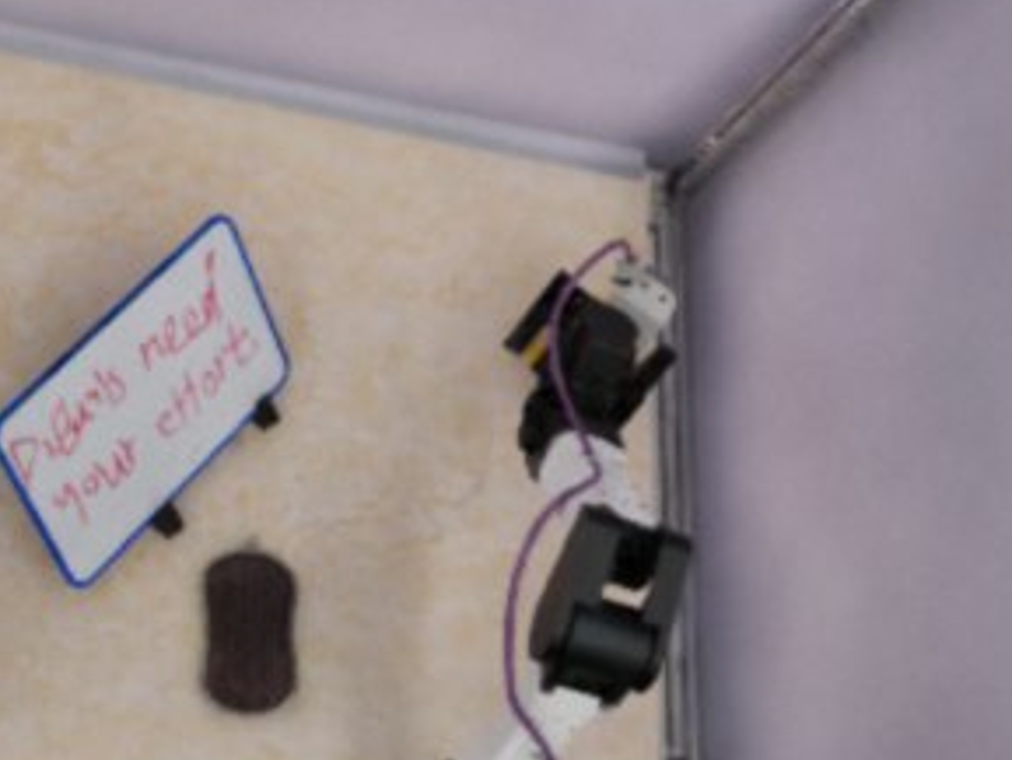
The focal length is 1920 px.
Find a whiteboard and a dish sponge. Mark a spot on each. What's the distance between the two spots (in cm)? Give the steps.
Whiteboard: at (197, 306), depth ≈ 171.8 cm
Dish sponge: at (236, 684), depth ≈ 171.8 cm
Offset in the image plane ≈ 34.1 cm
Depth offset = 171.8 - 171.8 = 0.0 cm
Total distance = √(offset in the image plane² + depth offset²) = √(34.1² + 0.0²) = 34.1 cm
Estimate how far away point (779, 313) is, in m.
1.922
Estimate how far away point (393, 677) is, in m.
1.793
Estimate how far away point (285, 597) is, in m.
1.768
